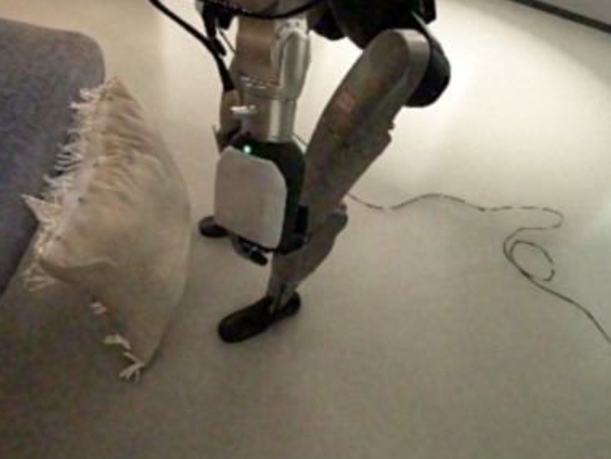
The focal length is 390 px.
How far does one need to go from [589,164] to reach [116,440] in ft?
6.645

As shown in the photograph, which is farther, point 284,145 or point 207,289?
point 207,289

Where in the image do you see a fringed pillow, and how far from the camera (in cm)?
(108, 252), 62.3 cm

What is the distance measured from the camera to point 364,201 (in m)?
1.273

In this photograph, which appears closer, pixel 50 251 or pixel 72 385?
pixel 50 251

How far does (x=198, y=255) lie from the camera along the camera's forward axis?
1.051 metres

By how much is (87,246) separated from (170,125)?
2.771 feet

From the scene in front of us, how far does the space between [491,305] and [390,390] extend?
0.419m

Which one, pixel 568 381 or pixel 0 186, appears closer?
pixel 0 186

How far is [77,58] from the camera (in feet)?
2.667

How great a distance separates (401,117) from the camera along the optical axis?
5.365ft

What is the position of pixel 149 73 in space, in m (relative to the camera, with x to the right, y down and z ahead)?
(-0.570, -0.606, 1.521)

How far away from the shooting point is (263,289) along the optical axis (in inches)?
40.03

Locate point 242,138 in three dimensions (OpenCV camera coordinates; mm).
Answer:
(-54, -88, 372)

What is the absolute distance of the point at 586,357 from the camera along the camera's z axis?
102.7 cm

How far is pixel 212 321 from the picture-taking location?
94.7cm

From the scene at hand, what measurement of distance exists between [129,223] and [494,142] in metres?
1.558

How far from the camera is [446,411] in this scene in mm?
888
